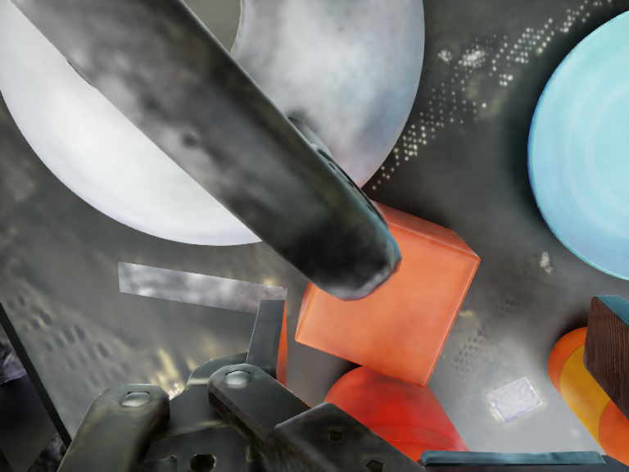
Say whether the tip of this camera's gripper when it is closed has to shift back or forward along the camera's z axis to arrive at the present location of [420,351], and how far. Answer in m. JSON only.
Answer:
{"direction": "forward", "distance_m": 0.021}

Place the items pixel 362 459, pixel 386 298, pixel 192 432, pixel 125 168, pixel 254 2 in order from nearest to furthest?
1. pixel 362 459
2. pixel 192 432
3. pixel 254 2
4. pixel 125 168
5. pixel 386 298

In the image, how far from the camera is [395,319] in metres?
0.190

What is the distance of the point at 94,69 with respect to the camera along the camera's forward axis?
0.286ft

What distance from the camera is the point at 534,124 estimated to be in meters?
0.207

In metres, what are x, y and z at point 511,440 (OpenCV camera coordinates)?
(0.083, 0.086, 0.247)

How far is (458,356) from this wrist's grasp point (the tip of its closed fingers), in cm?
7.9

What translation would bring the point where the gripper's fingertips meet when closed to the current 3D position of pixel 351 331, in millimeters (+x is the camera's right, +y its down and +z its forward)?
(-21, 9, 21)

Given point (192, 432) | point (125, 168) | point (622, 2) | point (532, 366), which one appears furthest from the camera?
point (532, 366)

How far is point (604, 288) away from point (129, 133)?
0.189 metres

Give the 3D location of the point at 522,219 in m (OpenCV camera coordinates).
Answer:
(0.081, -0.007, 0.228)

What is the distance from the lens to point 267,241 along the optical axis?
103mm

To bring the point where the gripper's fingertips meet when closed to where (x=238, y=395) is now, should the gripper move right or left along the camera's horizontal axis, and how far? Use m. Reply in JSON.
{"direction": "left", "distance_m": 0.047}

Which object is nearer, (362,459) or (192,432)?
(362,459)

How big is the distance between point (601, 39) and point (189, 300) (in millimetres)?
181

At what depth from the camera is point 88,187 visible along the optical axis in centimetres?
16.6

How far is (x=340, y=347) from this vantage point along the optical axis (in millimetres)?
192

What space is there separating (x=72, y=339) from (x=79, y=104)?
0.460 feet

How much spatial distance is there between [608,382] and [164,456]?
0.358ft

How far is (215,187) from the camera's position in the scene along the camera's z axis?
0.096 meters

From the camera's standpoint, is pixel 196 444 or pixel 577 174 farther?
pixel 577 174

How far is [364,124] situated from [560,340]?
13.0 cm

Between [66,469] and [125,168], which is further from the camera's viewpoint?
[125,168]

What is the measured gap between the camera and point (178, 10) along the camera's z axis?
0.086 m

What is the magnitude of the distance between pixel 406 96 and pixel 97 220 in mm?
134

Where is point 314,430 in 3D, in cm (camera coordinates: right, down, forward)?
(0.0, 3.0, 9.1)

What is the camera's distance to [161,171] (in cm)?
14.8
